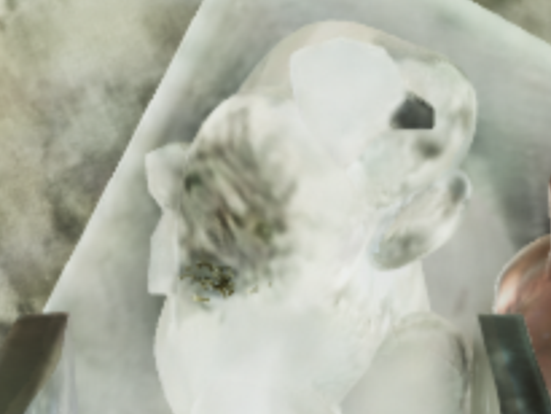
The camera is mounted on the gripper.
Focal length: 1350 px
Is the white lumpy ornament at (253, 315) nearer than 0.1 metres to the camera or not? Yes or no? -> no
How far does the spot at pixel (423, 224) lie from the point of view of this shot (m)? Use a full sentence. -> The range from the camera to the spot at pixel (423, 224) is 0.173 metres.
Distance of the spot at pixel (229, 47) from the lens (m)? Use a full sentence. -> The photo places the spot at pixel (229, 47) at a depth of 0.187 metres.
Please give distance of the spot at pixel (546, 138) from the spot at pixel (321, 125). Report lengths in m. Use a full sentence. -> The estimated distance from the spot at pixel (321, 125) to the spot at pixel (546, 138) is 0.055 metres.
